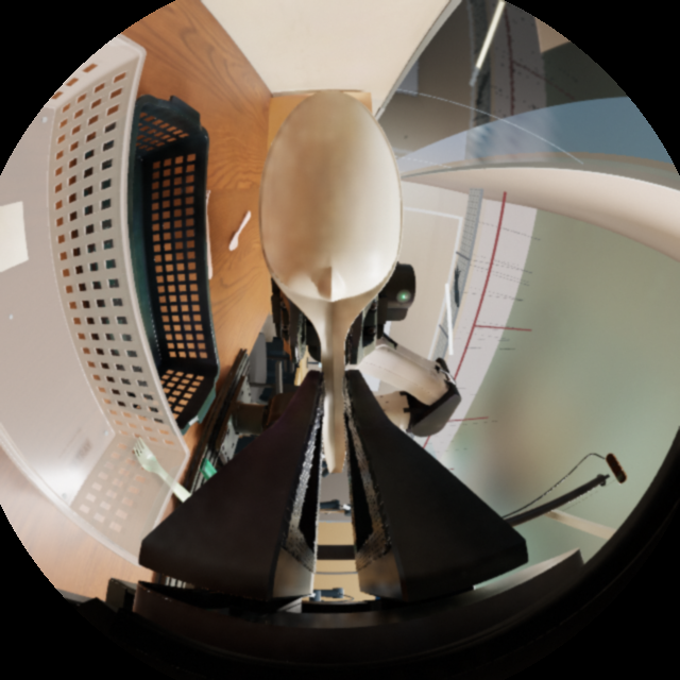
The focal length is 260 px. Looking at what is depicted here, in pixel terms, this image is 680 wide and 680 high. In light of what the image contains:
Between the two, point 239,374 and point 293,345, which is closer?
point 293,345

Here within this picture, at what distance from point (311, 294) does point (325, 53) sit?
0.686 metres

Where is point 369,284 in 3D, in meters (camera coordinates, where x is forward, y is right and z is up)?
(0.066, 0.008, 0.014)

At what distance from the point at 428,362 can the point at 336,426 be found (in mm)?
330

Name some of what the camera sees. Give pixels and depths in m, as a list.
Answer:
- dark plastic container [206, 392]: 0.262 m
- white spoon [340, 202]: 0.050 m
- translucent plastic container [72, 442]: 0.125 m

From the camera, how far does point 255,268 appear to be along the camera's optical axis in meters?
0.731

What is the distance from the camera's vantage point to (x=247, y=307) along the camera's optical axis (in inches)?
26.72

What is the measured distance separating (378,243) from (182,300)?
0.379 metres

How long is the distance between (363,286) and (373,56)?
2.254ft

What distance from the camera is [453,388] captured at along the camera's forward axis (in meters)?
0.391

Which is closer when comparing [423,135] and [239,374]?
[239,374]

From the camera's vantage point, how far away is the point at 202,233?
232 millimetres

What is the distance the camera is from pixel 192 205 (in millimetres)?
217

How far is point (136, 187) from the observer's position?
0.187m

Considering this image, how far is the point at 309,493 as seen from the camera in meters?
0.073

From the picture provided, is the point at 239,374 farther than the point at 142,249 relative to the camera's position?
Yes

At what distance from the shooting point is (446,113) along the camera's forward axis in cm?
67.2

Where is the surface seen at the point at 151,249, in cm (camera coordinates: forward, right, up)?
(22.8, -21.4, 10.3)
